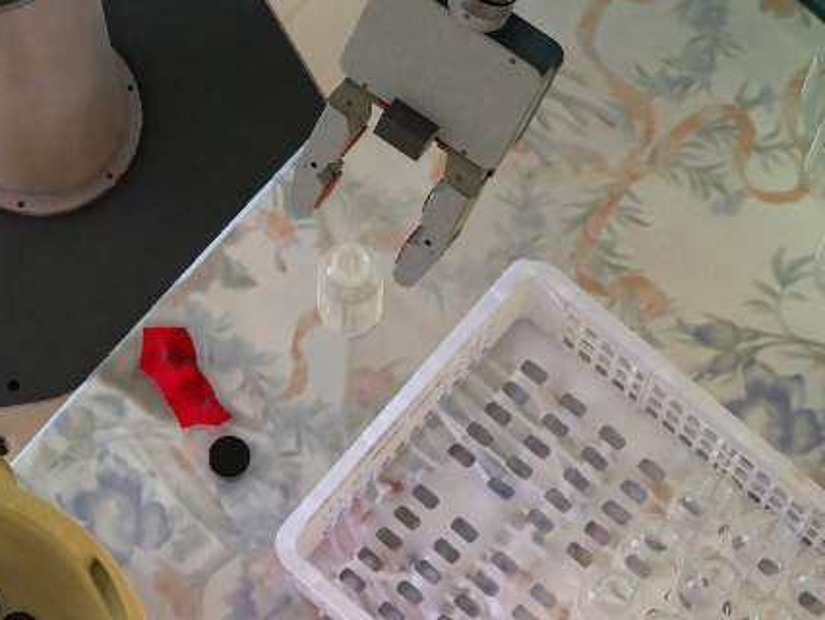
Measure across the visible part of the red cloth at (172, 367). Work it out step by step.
True size ~ 9.0 cm
Edge pixels: (151, 327), (201, 423)
Apparent size = sqrt((201 - 151)**2 + (423 - 327)**2) = 108 px
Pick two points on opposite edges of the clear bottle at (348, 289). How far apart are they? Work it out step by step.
True size ~ 5.2 cm
Edge pixels: (317, 289), (382, 289)
Apparent size = 382 - 317 = 65 px
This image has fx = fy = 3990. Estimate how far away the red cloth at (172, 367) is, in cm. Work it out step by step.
Distance from the camera = focal length * true size / apparent size = 3990 * 9.0 / 108 = 332.5 cm
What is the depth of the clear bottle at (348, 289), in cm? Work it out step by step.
Distance from the camera = focal length * true size / apparent size = 3990 * 5.2 / 65 = 319.2 cm
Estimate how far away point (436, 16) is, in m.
2.909
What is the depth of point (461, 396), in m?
3.291
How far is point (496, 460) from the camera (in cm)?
327.8
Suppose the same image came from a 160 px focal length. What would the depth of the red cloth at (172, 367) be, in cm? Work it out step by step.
Distance from the camera = focal length * true size / apparent size = 160 * 9.0 / 108 = 13.3 cm
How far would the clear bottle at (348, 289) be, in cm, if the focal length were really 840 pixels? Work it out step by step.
Distance from the camera = focal length * true size / apparent size = 840 * 5.2 / 65 = 67.2 cm
